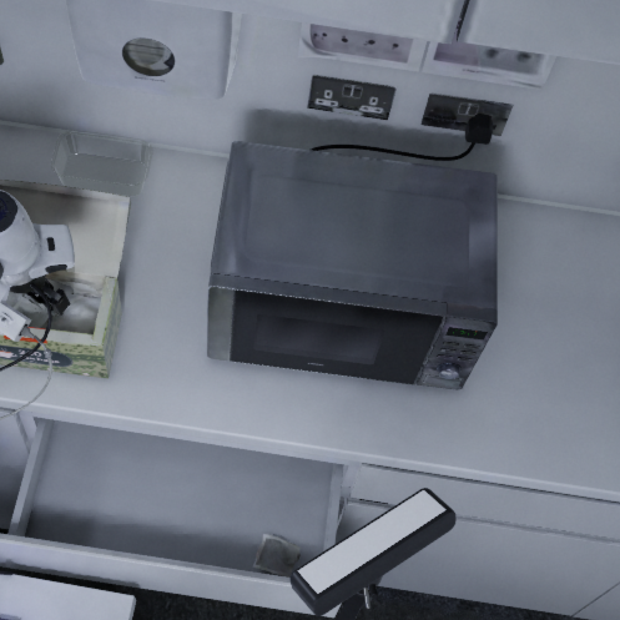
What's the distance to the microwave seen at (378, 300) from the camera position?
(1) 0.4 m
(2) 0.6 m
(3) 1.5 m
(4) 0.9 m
(3)
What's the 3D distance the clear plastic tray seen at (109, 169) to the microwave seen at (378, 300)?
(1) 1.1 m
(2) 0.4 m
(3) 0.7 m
(3)
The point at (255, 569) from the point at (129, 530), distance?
0.2 m
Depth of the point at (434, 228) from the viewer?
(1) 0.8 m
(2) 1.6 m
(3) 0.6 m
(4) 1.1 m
(2)
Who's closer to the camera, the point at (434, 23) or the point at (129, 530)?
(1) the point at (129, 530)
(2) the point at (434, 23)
(2)
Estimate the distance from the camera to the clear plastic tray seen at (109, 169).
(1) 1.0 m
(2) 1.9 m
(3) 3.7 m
(2)
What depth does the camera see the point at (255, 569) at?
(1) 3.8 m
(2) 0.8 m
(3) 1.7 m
(3)
